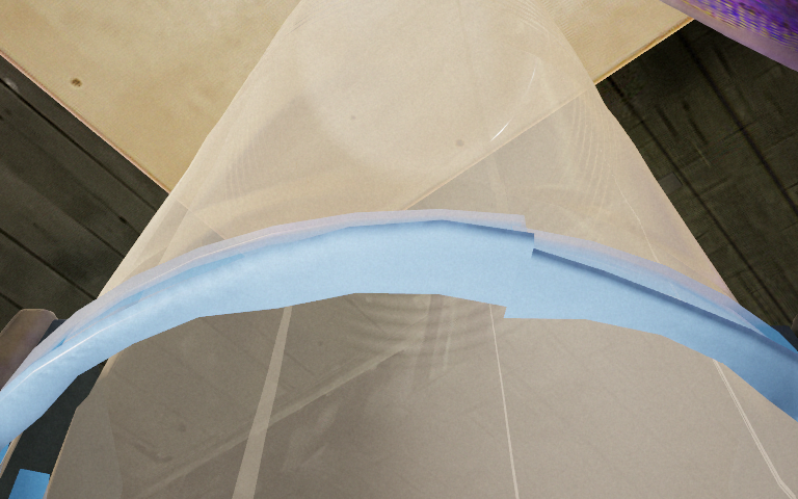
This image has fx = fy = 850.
Tell me how the hand must move, in its own frame, to be at the spot at pixel [747, 9]. In centimeters, please. Answer in a sentence.
The fingertips need to go 7.0 centimetres to the right, 1.4 centimetres up and 11.2 centimetres forward.
With 6 centimetres more along my pointing direction, would I still be short of the spot at pixel [699, 17]?
Yep
Could you work out how far sideways the hand must move to line up with the spot at pixel [765, 48]? In centimeters, please. Tell me briefly.
About 7.8 centimetres to the right.
